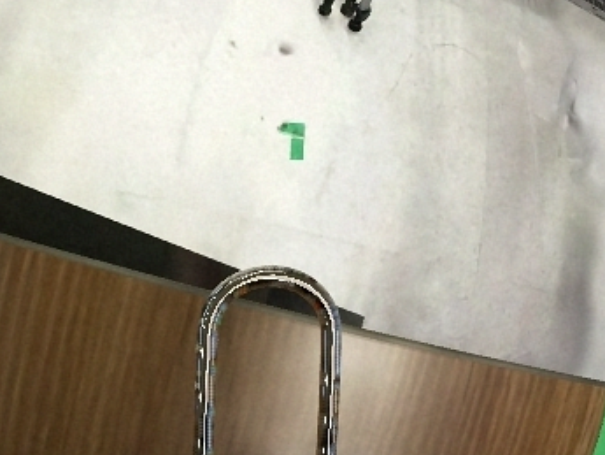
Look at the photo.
Need to know the nearer one: the spot at pixel <199, 401> or the spot at pixel <97, 376>.
Answer:
the spot at pixel <199, 401>
I need the actual distance from the spot at pixel <199, 401> to the spot at pixel <435, 352>, not the on-screen one.
Answer:
roughly 7.0 cm
Find the depth of the spot at pixel <113, 369>.
Answer:
roughly 9.6 cm
Work out how far the spot at pixel <160, 441> is from the camera's viewpoint.
Answer:
roughly 9.5 cm
Quick check: how far is the spot at pixel <97, 376> from the spot at pixel <246, 357>?
Answer:
roughly 3.5 cm
Camera distance of the spot at pixel <246, 357>?
Answer:
roughly 10.2 cm
